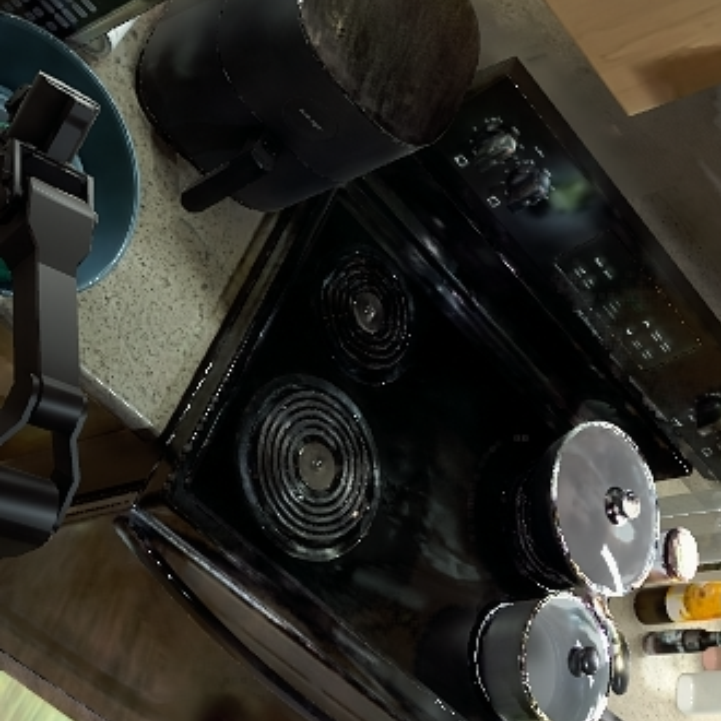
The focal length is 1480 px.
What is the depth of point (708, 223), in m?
2.058
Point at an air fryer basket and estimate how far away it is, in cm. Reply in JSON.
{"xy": [180, 92], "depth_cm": 173.4}
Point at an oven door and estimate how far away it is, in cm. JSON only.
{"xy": [143, 676], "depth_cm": 212.1}
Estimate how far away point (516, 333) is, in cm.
216.9
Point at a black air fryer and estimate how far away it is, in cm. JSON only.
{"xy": [339, 25], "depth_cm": 164.7}
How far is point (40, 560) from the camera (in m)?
1.888
